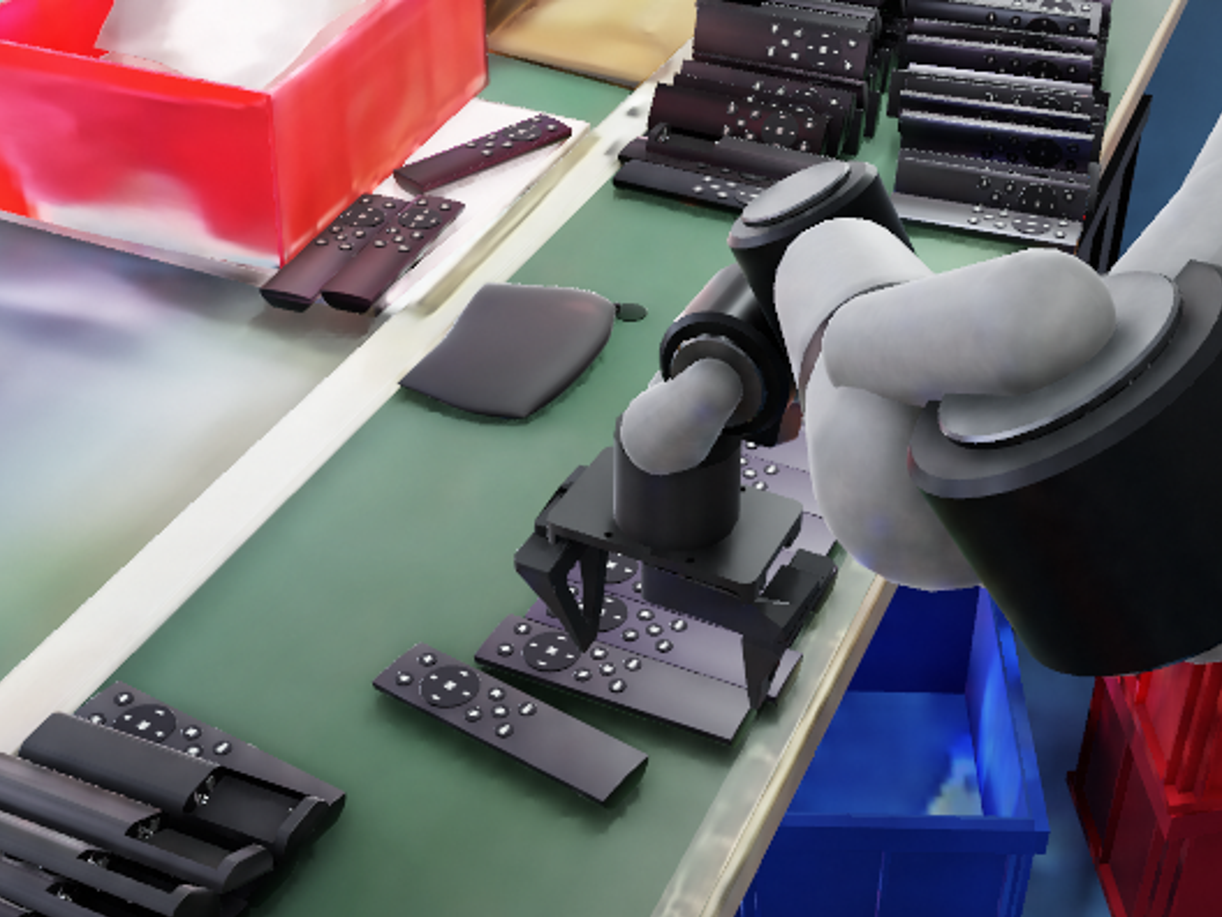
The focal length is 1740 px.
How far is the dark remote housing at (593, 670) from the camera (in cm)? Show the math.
True size ~ 17.1 cm
Edge pixels: (488, 636), (752, 722)
Size in pixels = sqrt((752 - 488)**2 + (722 - 636)**2) = 278 px
Distance from the camera = focal length * true size / size in pixels = 1740 * 17.1 / 278 = 107.0 cm
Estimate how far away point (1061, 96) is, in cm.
153.1
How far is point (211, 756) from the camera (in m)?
0.95
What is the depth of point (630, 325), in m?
1.36
